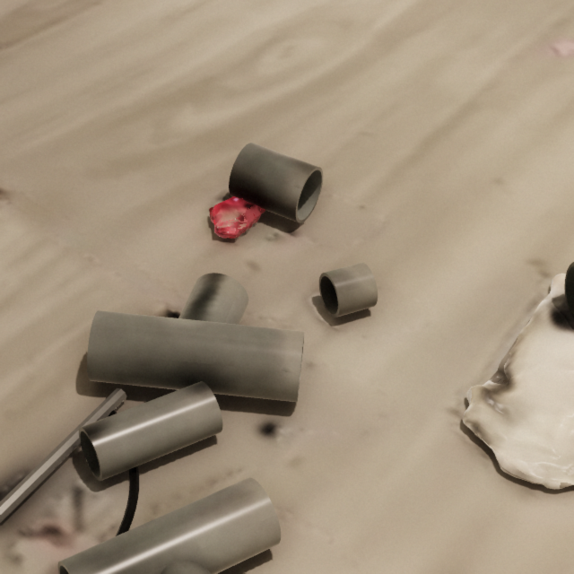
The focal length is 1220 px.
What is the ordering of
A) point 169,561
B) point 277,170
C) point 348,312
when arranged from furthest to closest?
1. point 277,170
2. point 348,312
3. point 169,561

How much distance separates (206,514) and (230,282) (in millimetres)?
147

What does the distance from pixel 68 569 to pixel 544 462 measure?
0.225 meters

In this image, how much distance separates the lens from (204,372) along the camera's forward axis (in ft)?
1.906

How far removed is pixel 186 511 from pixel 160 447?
5.1 centimetres

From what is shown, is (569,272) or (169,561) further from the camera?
(569,272)

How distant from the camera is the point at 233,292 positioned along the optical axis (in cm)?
61.8

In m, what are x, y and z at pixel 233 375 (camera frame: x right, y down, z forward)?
(-0.025, 0.042, 0.581)

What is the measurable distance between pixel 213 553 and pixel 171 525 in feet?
0.069

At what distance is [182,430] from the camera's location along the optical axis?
0.560 m

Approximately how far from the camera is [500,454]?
575 millimetres

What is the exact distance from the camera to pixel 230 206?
69.0 cm

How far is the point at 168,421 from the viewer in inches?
21.94

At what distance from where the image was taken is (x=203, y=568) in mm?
502

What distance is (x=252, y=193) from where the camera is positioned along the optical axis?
692mm

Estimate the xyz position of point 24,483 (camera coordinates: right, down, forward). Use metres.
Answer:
(-0.118, 0.088, 0.548)

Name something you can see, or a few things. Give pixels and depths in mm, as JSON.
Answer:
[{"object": "pipe tee", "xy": [115, 353], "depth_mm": 581}, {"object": "steel rod", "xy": [116, 395], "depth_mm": 590}, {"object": "red scrap", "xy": [227, 216], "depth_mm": 685}]

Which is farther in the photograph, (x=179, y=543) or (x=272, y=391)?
(x=272, y=391)
